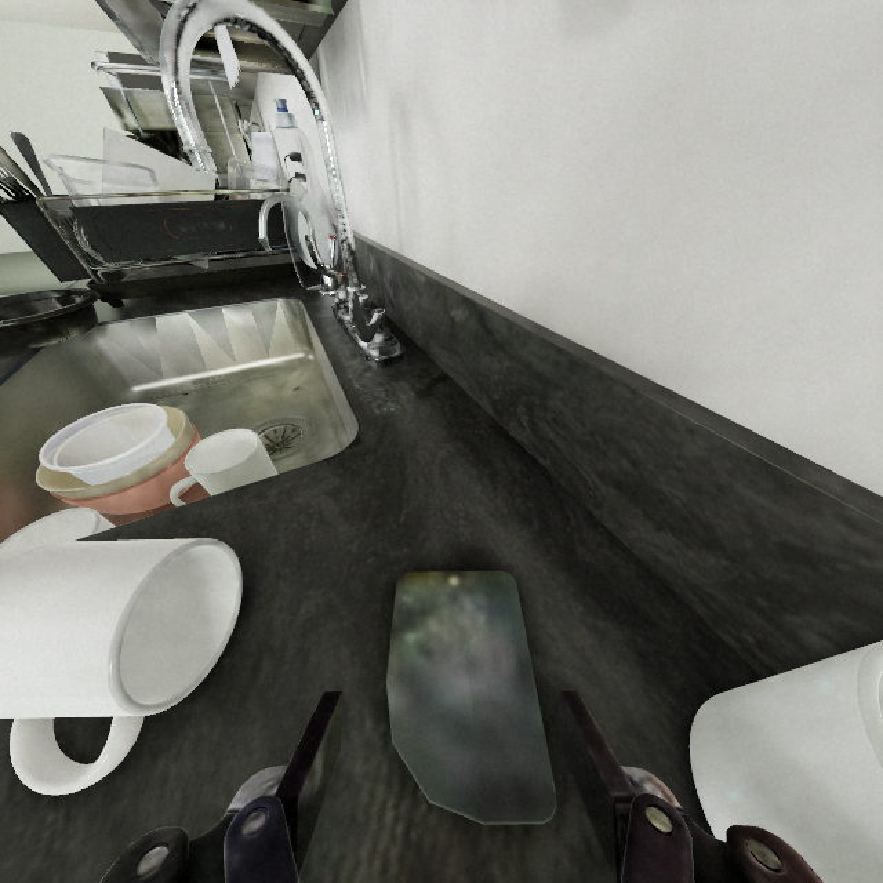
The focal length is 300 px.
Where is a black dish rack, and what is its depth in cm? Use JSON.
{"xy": [149, 224], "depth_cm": 53.1}
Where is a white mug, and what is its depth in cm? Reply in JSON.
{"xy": [169, 625], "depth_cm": 16.6}
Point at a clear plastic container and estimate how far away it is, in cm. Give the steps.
Pixel: (113, 180)
Opposite edges: (56, 173), (159, 186)
Span in pixels = √((159 − 56)² + (186 − 173)²) = 104 px
Physical span ≈ 18.6 cm
Distance from the camera = focal length × physical span ÷ span in pixels = 300 × 18.6 ÷ 104 = 53.7 cm
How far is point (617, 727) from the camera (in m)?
0.14
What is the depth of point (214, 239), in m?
0.58
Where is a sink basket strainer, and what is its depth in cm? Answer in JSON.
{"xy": [282, 438], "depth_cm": 54.1}
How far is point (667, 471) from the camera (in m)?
0.16
